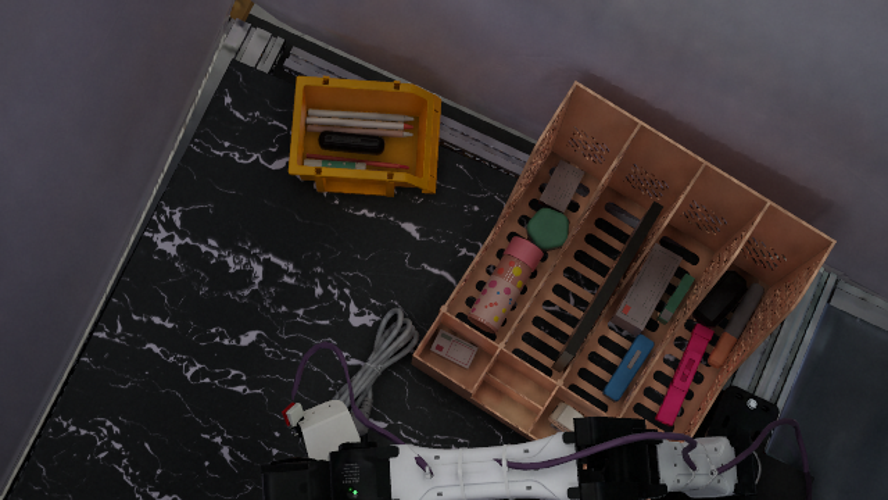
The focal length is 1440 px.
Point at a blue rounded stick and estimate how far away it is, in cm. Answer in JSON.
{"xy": [625, 375], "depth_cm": 175.6}
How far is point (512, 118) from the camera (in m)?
1.861
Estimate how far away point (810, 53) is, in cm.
116.3
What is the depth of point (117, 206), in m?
1.717
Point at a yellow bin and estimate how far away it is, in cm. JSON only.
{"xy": [400, 95], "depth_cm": 177.5}
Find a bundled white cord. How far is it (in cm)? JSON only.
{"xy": [394, 331], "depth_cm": 174.6}
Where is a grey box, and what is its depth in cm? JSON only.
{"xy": [636, 317], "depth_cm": 174.2}
